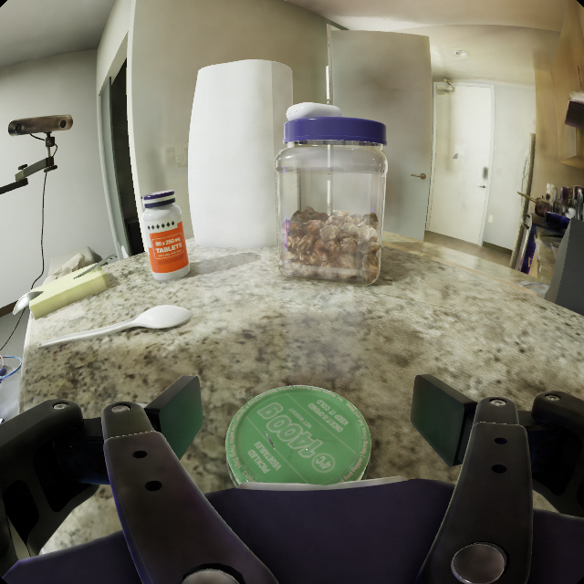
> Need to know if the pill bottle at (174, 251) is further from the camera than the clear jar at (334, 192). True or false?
True
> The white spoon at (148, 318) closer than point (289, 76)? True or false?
True
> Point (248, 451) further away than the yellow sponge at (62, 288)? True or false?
False
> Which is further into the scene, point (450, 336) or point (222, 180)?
Point (222, 180)
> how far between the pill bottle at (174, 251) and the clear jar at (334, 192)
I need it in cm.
Approx. 19.3 cm
